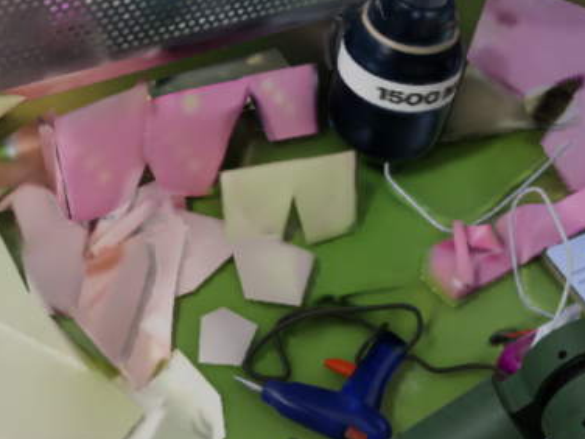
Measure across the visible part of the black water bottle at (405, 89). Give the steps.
Real size ≈ 12.5 cm
Endpoints: (328, 66), (451, 103)
Apparent size = √((451 - 328)² + (103 - 66)²) = 128 px
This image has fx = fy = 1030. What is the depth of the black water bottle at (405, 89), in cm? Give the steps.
Depth = focal length × real size / apparent size = 1030 × 12.5 / 128 = 100.6 cm
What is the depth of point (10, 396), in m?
0.790
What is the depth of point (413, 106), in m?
0.971
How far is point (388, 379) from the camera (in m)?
0.852
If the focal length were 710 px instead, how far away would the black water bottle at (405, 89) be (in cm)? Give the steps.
Depth = focal length × real size / apparent size = 710 × 12.5 / 128 = 69.3 cm
